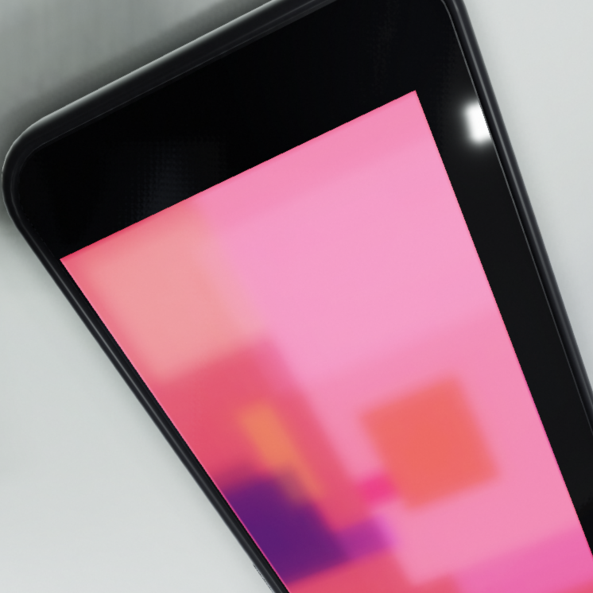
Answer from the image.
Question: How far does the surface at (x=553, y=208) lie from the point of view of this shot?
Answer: 13.5 cm

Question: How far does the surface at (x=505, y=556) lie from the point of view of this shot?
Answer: 16.2 cm

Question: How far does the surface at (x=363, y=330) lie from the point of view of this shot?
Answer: 13.3 cm

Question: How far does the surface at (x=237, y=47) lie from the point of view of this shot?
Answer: 10.9 cm

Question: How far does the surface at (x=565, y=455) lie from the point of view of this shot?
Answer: 14.9 cm

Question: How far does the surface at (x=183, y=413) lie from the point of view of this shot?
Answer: 13.9 cm

